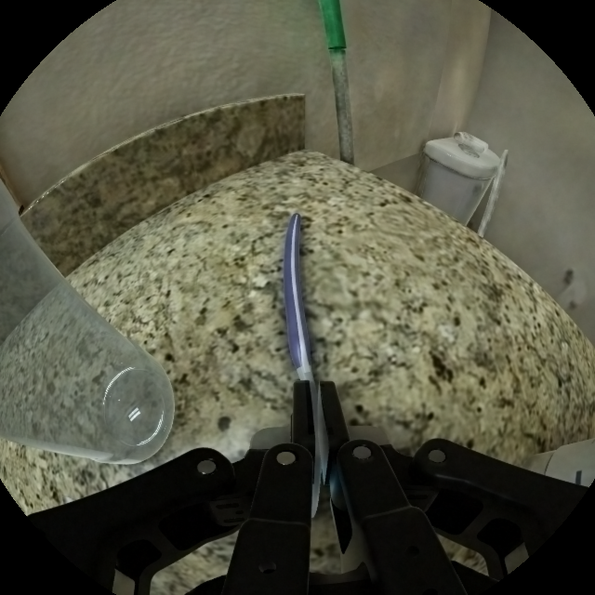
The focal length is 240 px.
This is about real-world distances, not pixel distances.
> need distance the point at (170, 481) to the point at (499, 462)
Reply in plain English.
The straight-line distance between the point at (170, 481) and the point at (499, 462) is 8 cm.
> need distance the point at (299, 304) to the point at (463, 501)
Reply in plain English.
The straight-line distance between the point at (299, 304) and the point at (463, 501) is 11 cm.
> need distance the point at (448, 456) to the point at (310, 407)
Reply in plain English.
The straight-line distance between the point at (448, 456) and the point at (310, 407) is 5 cm.
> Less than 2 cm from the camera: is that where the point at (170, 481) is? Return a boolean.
False
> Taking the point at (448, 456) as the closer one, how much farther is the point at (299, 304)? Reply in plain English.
Taking the point at (448, 456) as the reference, the point at (299, 304) is farther away by 8 cm.
